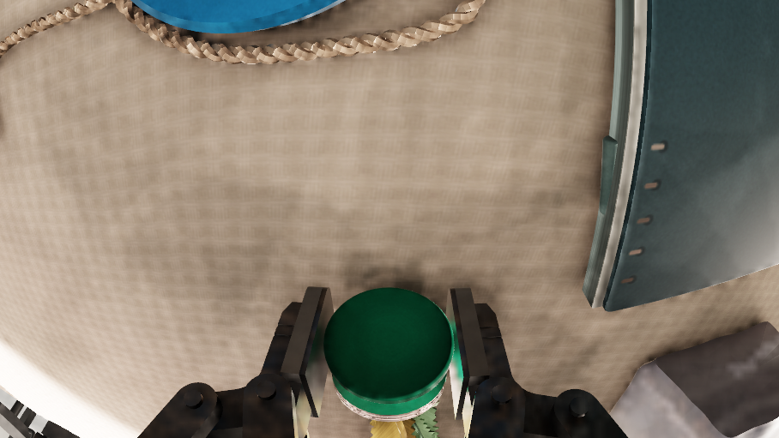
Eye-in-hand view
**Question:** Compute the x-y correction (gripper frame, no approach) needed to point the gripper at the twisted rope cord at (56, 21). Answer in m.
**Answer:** left 0.115, up 0.105

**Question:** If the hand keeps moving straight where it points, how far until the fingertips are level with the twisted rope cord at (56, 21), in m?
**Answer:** 0.014

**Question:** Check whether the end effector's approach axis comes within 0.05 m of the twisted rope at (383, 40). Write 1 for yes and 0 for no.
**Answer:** 0

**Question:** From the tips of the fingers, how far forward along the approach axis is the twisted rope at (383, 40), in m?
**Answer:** 0.012

